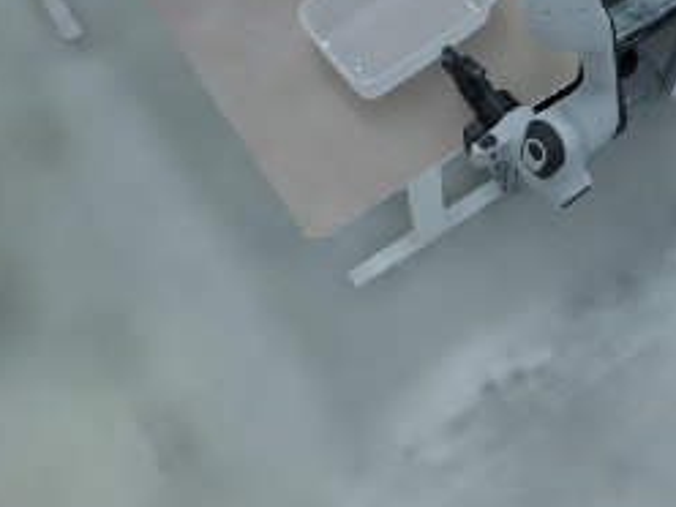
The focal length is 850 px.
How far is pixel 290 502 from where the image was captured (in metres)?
2.279

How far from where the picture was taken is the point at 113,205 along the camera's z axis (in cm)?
257.2

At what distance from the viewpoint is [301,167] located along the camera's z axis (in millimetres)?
1549

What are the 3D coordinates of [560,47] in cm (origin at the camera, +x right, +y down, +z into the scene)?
(30.1, -28.3, 111.9)

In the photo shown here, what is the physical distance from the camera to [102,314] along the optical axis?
2.487m

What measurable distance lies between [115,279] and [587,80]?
159.6 cm

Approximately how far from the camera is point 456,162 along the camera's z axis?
2.468 m

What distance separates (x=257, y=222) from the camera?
8.204 feet

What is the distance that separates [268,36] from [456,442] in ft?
3.860

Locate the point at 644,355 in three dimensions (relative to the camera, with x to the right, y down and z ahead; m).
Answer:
(0.834, 0.287, 2.236)

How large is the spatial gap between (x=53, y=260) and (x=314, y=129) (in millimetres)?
1228

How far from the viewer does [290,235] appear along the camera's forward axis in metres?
2.476

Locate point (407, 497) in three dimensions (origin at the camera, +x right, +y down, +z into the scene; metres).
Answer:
(0.186, 0.620, 2.236)

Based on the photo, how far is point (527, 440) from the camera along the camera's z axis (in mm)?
2226

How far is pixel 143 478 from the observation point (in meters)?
2.352
